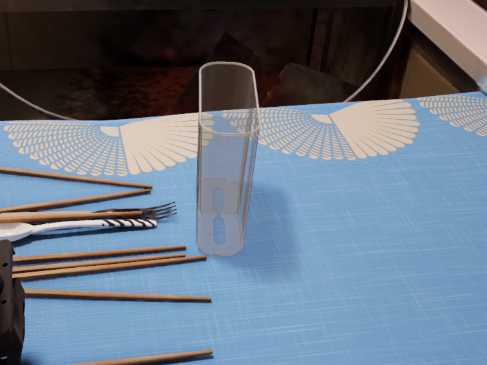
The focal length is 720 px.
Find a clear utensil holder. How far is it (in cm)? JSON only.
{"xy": [236, 162], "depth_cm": 65.3}
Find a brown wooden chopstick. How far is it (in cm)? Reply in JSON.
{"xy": [58, 216], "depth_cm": 74.0}
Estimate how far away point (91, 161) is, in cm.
85.1
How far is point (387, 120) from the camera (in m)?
0.961
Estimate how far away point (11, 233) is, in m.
0.733
